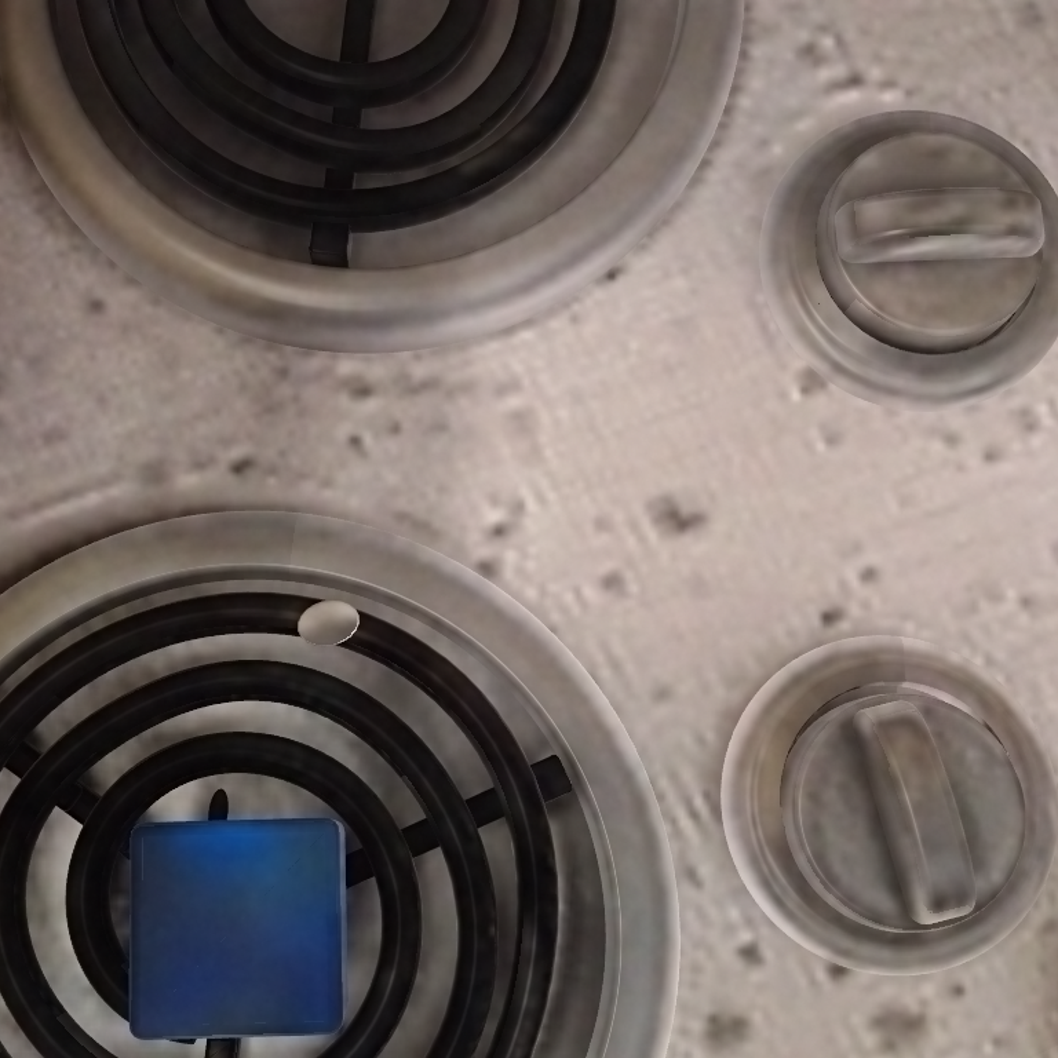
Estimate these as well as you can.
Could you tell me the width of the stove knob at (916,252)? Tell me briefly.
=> 3.8 cm or so.
